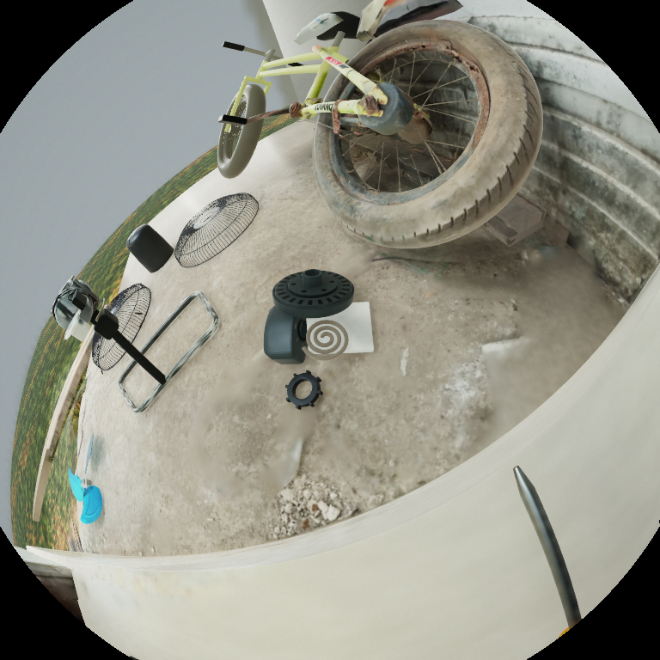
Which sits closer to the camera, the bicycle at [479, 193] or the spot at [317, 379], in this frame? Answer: Looking at the bicycle at [479, 193] and the spot at [317, 379], the camera sits closer to the bicycle at [479, 193].
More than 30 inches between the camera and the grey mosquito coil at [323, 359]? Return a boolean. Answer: false
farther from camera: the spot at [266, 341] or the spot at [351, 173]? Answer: Of the spot at [266, 341] and the spot at [351, 173], the one with the larger depth is the spot at [351, 173].
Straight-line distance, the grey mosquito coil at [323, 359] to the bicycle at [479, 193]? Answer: As the crow flies, the grey mosquito coil at [323, 359] to the bicycle at [479, 193] is 11.1 inches.
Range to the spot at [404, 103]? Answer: By my estimate, the spot at [404, 103] is 10.7 inches from the camera.
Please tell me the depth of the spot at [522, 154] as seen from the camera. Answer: From where the picture was taken, the spot at [522, 154] is about 7.8 inches away.
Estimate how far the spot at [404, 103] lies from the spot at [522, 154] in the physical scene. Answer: Measured in 3D, the distance from the spot at [522, 154] to the spot at [404, 103] is 7.3 inches.
